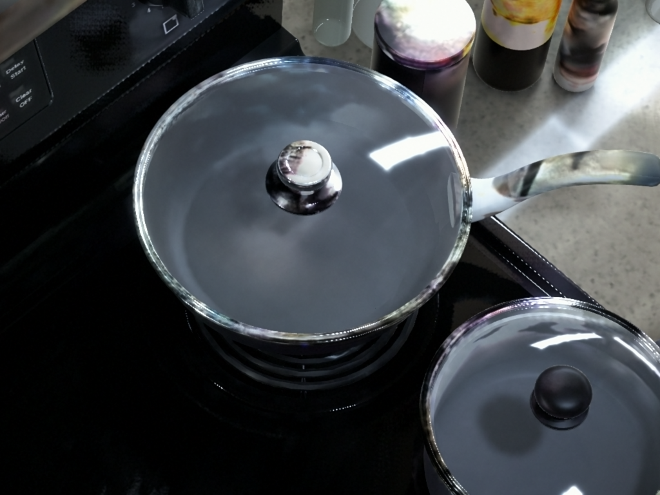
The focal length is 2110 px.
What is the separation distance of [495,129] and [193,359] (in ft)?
1.221

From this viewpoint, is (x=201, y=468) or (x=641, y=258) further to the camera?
(x=641, y=258)

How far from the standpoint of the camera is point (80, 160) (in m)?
1.698

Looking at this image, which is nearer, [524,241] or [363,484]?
[363,484]

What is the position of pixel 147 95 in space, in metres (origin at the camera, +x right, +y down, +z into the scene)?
(-0.148, -0.123, 1.710)

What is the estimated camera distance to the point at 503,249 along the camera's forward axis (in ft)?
5.673

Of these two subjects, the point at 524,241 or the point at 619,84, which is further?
the point at 619,84

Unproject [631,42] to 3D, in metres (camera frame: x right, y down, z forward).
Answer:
(0.273, -0.186, 1.915)

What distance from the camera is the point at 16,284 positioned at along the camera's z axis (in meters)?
1.686

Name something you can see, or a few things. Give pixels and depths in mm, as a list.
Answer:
- bottle (522,29): 1795 mm
- pale cylinder (326,23): 1862 mm
- frying pan (645,164): 1654 mm

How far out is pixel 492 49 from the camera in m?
1.835

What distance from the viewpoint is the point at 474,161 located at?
1.840 meters

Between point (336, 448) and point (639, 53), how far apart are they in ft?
1.669

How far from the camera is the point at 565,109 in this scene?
187.3 cm

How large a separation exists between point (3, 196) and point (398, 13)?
36.1cm

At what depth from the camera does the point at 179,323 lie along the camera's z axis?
168.1 centimetres

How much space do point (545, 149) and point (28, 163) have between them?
1.580 ft

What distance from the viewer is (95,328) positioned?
1681 millimetres
